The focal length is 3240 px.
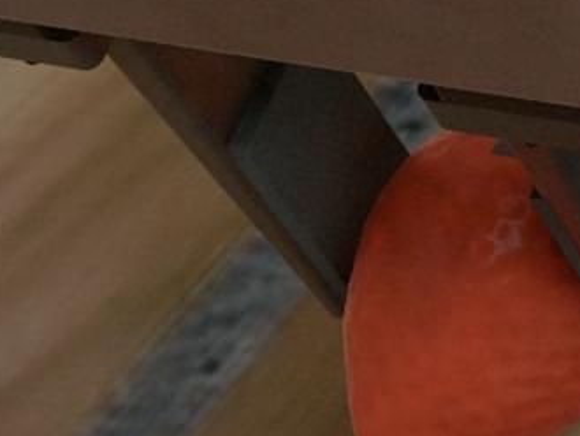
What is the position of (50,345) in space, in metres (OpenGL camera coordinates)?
(-0.044, -0.023, -0.592)

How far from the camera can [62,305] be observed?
599 millimetres

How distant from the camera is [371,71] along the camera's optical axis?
13.41 inches

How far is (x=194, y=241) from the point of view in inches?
23.76

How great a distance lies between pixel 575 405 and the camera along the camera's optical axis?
1.360 feet

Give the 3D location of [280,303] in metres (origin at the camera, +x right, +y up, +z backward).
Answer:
(-0.002, -0.015, -0.586)

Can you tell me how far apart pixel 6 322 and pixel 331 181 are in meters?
0.19

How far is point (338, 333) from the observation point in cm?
57.7

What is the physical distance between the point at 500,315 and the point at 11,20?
74 mm

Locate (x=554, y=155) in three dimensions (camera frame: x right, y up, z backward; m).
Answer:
(0.030, 0.007, -0.367)

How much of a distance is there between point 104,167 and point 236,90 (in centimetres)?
22.2

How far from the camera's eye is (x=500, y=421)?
1.350ft

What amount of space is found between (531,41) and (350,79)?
0.10 meters

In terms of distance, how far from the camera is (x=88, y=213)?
616 mm

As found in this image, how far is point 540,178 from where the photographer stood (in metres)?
0.37

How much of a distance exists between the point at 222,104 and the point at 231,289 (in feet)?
0.63

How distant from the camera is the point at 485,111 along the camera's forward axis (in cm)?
34.7
